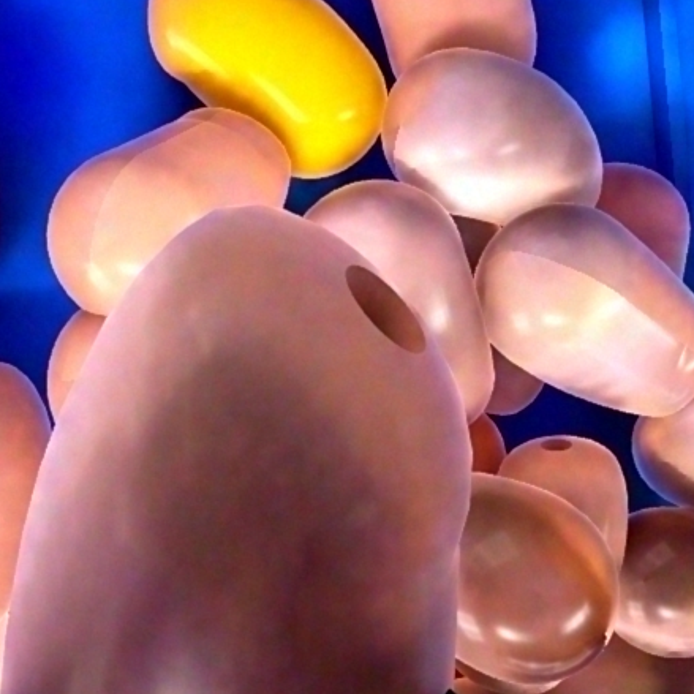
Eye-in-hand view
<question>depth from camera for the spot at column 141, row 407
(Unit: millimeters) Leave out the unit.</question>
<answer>82</answer>
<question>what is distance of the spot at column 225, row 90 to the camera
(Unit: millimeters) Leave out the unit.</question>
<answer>358</answer>
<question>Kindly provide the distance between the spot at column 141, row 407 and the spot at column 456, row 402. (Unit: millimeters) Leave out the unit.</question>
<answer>37</answer>
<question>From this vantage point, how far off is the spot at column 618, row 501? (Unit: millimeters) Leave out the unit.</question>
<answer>364</answer>
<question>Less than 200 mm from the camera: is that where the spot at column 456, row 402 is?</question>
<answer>Yep.</answer>
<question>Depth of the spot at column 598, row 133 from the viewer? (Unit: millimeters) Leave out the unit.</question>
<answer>457</answer>
